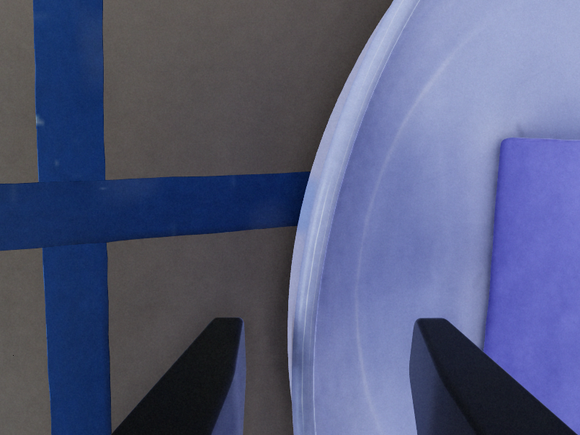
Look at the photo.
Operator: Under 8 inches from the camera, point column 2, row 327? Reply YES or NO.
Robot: YES
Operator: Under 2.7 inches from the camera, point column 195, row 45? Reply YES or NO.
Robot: NO
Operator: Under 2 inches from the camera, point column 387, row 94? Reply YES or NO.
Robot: NO
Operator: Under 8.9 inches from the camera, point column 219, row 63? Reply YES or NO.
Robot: YES
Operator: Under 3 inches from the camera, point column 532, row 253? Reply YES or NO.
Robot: NO
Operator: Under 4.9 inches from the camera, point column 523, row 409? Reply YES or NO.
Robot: YES
